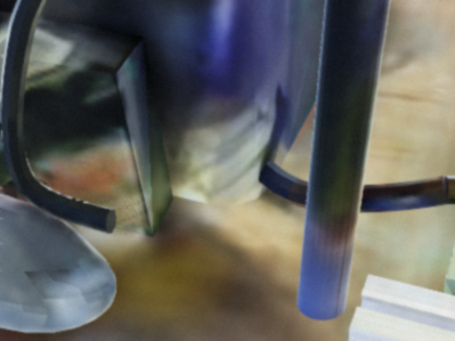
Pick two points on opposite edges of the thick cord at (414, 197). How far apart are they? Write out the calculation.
True size ≈ 1.5 cm
Opposite edges: (413, 181), (415, 208)
Size in pixels = √((415 - 413)² + (208 - 181)²) = 27 px
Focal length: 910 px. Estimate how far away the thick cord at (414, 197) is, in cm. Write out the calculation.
Depth = focal length × true size / size in pixels = 910 × 1.5 / 27 = 50.6 cm
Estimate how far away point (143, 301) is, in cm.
51.8
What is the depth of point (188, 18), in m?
0.467
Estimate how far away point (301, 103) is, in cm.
60.9
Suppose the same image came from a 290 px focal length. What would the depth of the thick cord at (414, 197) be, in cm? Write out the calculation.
Depth = focal length × true size / size in pixels = 290 × 1.5 / 27 = 16.1 cm
